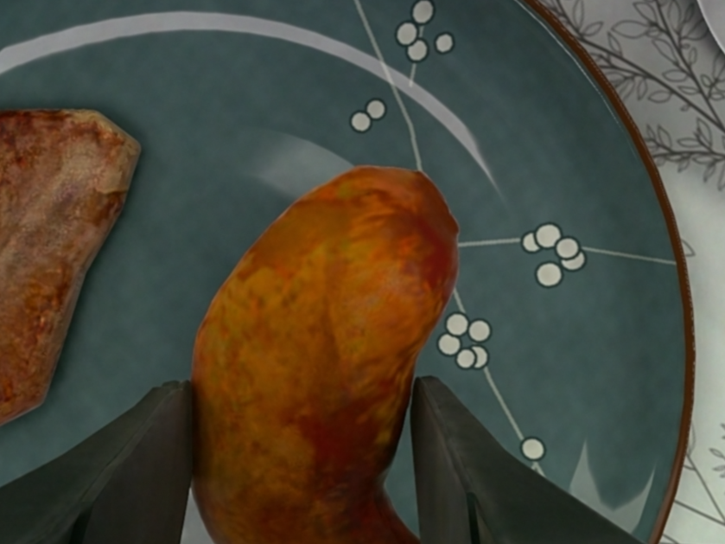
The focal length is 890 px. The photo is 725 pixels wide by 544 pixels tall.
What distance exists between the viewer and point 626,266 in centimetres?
20.4

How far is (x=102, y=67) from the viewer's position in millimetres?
209

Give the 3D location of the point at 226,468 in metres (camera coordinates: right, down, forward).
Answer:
(-0.022, 0.031, 0.141)

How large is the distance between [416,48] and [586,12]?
0.162 ft

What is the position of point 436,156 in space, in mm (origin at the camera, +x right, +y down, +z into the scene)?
(18, -28, 213)

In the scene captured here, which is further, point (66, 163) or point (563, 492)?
point (66, 163)

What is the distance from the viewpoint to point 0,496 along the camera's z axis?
93 mm

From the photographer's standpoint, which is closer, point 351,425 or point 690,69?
point 351,425

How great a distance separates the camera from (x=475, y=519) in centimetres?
9.1

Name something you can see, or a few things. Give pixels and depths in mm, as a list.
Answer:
- orange chicken wing (320,443): 135 mm

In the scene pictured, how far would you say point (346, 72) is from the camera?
21.1 centimetres

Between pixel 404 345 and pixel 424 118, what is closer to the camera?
pixel 404 345

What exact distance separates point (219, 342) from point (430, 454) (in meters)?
0.038

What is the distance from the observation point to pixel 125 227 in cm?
21.3

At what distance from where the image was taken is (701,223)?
227mm

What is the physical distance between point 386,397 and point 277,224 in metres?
0.031

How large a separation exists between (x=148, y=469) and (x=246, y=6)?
0.125 meters

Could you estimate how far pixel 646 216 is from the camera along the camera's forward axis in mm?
200
